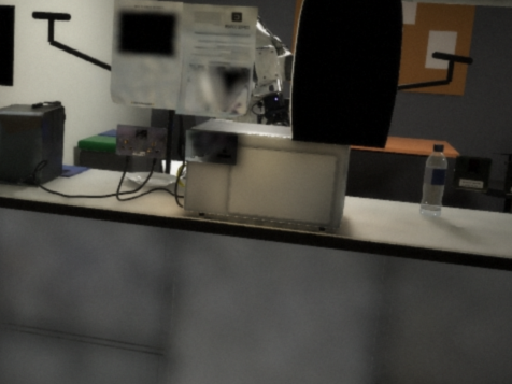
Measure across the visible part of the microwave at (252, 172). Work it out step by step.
Actual size ≈ 43.9 cm
Endpoints: (186, 164), (346, 184)
Size in the image = √((346 − 186)² + (184 − 164)²) = 161 px
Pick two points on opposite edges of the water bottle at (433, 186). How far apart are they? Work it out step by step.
Actual size ≈ 20.4 cm
Endpoints: (429, 217), (438, 151)
Size in the image = √((438 − 429)² + (217 − 151)²) = 67 px
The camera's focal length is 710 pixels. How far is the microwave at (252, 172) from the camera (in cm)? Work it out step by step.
Distance = focal length × actual size ÷ size in the image = 710 × 43.9 ÷ 161 = 193.6 cm
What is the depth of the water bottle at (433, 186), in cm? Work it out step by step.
Distance = focal length × actual size ÷ size in the image = 710 × 20.4 ÷ 67 = 216.2 cm
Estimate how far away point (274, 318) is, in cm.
198.8
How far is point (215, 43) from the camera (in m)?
1.890
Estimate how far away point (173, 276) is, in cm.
204.1
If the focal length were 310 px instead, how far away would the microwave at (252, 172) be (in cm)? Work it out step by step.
Distance = focal length × actual size ÷ size in the image = 310 × 43.9 ÷ 161 = 84.5 cm
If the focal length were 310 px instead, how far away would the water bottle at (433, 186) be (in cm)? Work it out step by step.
Distance = focal length × actual size ÷ size in the image = 310 × 20.4 ÷ 67 = 94.4 cm
